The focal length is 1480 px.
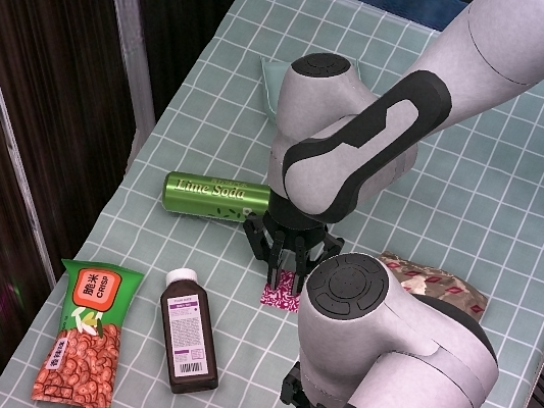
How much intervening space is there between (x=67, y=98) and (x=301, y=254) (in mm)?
564

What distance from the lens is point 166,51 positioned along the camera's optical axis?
2.63m

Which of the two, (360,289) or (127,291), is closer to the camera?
(360,289)

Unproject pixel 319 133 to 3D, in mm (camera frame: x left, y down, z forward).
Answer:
(-55, -81, 1679)

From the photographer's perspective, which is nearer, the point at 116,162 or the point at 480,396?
the point at 480,396

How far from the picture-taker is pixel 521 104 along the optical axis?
2.09 metres

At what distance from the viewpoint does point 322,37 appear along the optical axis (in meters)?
2.16

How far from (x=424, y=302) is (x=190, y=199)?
2.431 feet

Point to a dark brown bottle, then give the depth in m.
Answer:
(194, 307), 1.892 m

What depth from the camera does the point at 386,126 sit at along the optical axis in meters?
1.57

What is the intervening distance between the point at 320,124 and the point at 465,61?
0.859 feet

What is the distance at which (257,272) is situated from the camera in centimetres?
196.0

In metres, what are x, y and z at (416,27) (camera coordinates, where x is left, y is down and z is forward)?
(-0.213, -0.260, 2.167)

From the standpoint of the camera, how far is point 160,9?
253.1cm

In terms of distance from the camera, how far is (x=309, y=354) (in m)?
1.29

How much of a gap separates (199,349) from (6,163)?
0.34m

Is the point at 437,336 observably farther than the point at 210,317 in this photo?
No

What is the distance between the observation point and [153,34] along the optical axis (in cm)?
257.2
